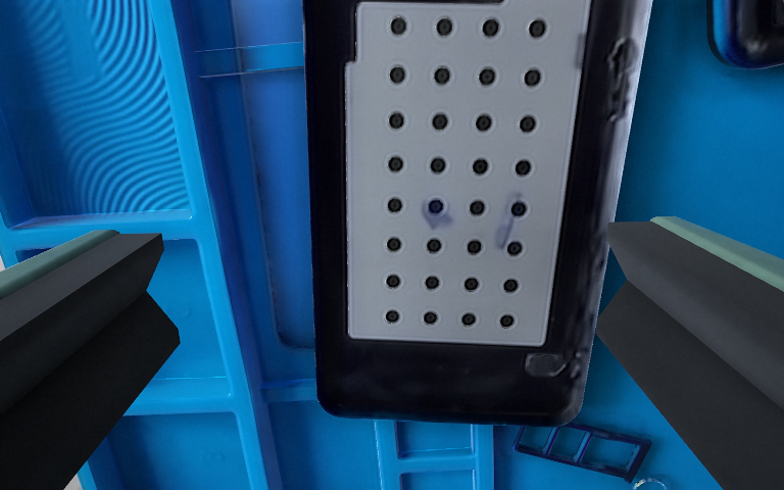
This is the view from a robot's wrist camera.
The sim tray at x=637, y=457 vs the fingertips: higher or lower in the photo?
In the photo, the sim tray at x=637, y=457 appears lower than the fingertips.
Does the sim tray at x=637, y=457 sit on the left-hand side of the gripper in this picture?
nope
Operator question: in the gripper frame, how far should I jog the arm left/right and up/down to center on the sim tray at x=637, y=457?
You'd move 0.073 m right and 0.071 m down.
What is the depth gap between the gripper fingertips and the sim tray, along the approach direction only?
Around 0.023 m to go.
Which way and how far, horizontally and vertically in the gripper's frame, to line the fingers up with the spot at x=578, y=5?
Go 0.041 m right and 0.050 m up.
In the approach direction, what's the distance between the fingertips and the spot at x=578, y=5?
Approximately 0.020 m.
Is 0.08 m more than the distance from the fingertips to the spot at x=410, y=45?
yep
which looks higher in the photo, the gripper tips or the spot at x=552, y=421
In the photo, the gripper tips appear higher than the spot at x=552, y=421.
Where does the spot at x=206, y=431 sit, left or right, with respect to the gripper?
Confirmed: left.
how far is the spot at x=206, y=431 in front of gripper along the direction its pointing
It's 0.032 m.
